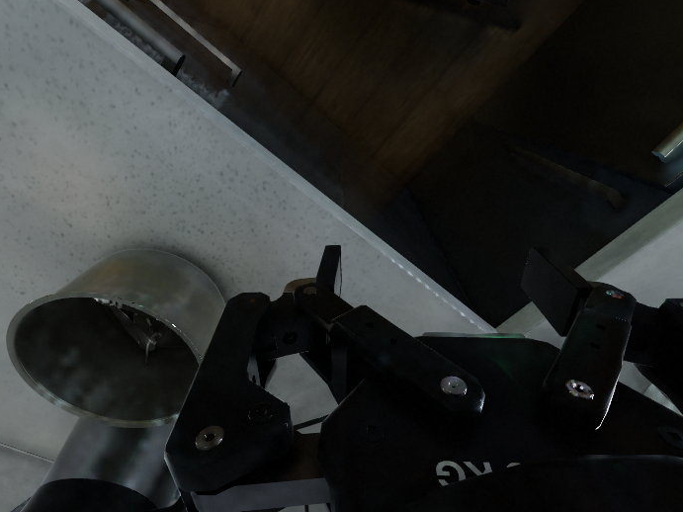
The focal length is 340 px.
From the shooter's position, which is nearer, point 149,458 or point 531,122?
point 149,458

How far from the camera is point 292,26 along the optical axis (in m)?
1.039

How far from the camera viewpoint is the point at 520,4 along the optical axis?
100.8 cm

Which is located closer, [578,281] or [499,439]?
[499,439]

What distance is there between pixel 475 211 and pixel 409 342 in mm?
702

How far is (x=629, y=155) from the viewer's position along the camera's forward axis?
46.9 cm

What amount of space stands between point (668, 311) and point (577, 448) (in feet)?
0.224

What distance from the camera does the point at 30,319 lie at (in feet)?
1.014

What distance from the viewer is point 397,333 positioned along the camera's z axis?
8.6 centimetres

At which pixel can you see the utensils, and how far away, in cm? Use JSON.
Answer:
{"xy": [142, 333], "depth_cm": 40.9}

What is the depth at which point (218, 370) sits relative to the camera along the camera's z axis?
82mm

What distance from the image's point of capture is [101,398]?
368 millimetres

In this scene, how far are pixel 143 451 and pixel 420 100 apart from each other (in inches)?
45.89

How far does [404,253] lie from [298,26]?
897 millimetres

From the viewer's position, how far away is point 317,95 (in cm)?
112.9

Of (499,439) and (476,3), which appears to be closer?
(499,439)

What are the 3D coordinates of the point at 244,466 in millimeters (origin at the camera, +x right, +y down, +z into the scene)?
(-19, 41, 66)

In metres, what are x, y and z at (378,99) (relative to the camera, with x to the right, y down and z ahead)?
(0.125, -0.526, 1.133)
